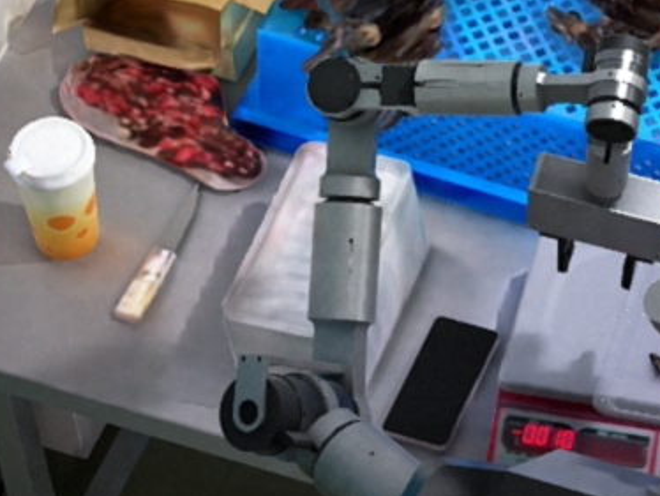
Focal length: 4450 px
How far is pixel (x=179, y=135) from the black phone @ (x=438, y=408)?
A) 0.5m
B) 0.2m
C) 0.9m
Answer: A) 0.5m
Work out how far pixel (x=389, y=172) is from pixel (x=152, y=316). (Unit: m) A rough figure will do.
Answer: 0.3m
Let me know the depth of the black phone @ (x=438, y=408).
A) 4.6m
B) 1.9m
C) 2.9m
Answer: A) 4.6m
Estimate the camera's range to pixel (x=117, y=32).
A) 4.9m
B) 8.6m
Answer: A) 4.9m
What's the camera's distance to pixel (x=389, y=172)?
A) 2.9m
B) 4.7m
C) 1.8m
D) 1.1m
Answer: B) 4.7m
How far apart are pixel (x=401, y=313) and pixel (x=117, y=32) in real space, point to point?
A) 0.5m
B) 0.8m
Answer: A) 0.5m
